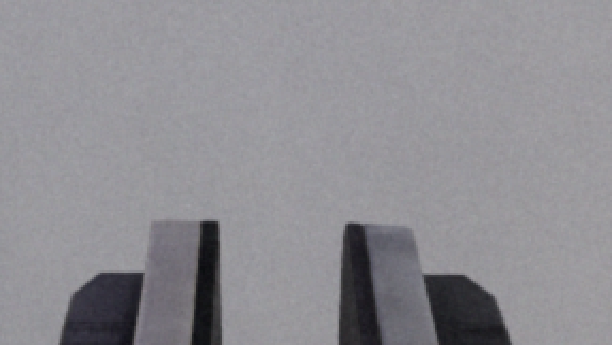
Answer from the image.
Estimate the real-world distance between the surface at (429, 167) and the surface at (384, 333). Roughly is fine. roughly 17 cm
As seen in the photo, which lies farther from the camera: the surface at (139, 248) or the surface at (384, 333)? The surface at (139, 248) is deeper.
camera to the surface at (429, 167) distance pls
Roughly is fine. I'd estimate 29 cm.
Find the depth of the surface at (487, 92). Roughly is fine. I'd estimate 29 cm.
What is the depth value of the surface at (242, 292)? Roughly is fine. That's 30 cm.
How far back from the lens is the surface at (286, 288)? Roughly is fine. About 30 cm.
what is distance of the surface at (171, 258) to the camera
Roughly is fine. 14 cm or so.
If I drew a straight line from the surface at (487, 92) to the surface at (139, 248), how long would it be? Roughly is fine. approx 7 cm
